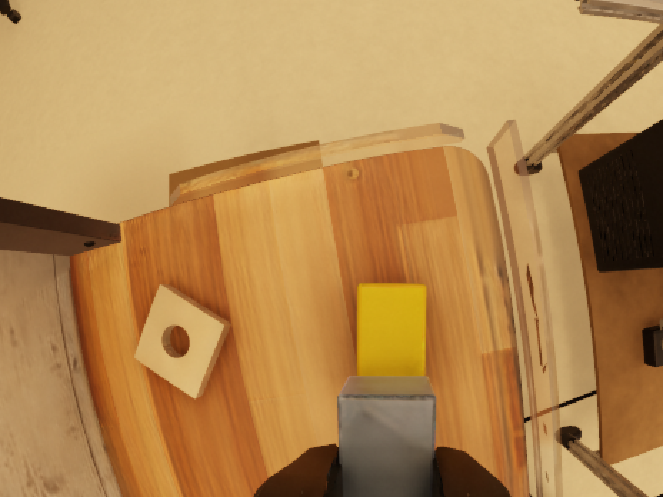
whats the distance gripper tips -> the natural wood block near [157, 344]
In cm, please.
13.7 cm.
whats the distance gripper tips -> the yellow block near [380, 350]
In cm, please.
5.5 cm.
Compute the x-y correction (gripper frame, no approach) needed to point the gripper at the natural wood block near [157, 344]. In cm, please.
11.9 cm left, then 3.4 cm up.
